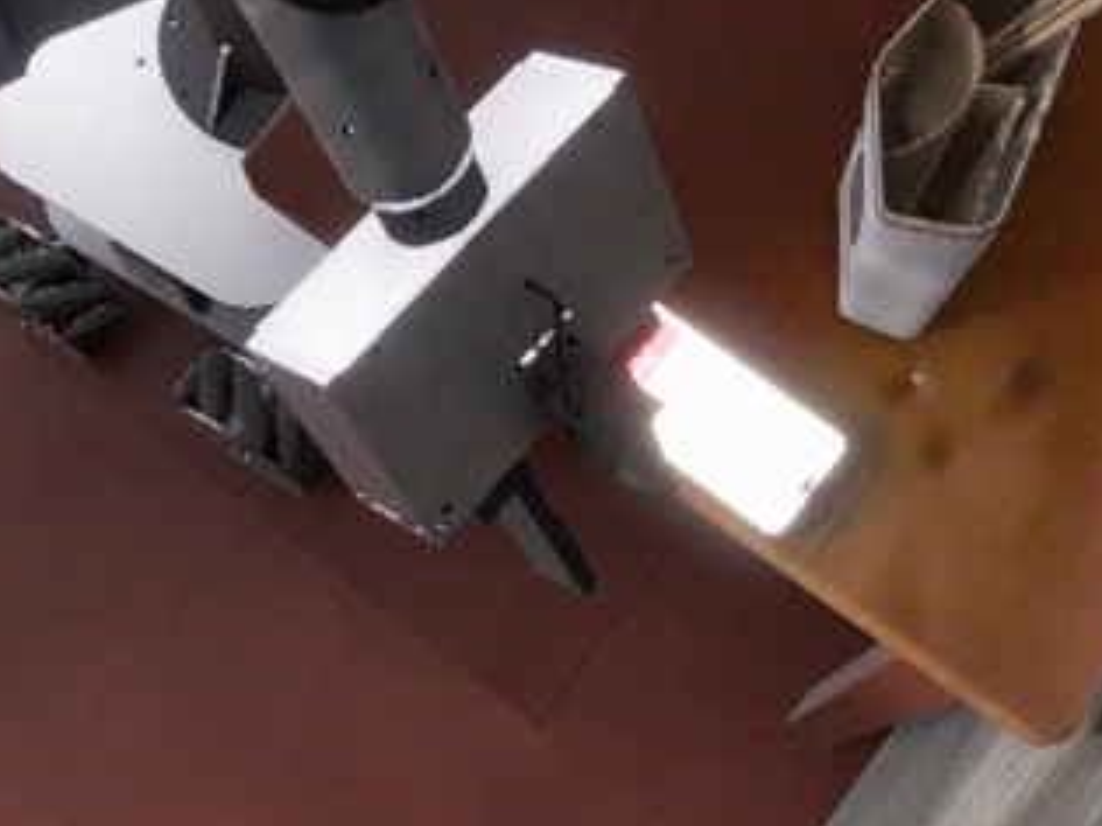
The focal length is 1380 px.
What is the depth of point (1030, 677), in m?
0.76
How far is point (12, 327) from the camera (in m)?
1.65
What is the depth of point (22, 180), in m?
1.35
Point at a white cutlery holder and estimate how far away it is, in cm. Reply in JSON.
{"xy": [946, 211], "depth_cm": 80.6}
